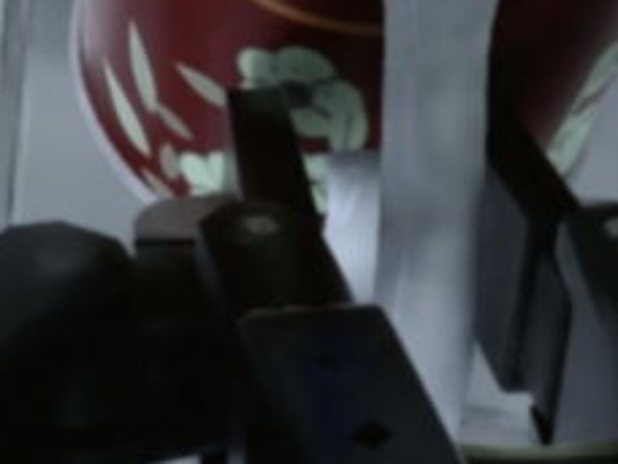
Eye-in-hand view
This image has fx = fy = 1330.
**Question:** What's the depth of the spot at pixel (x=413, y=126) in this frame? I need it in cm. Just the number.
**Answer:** 15

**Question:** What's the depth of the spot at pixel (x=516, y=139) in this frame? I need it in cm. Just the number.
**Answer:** 16

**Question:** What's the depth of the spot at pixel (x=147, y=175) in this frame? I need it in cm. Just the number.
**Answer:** 21

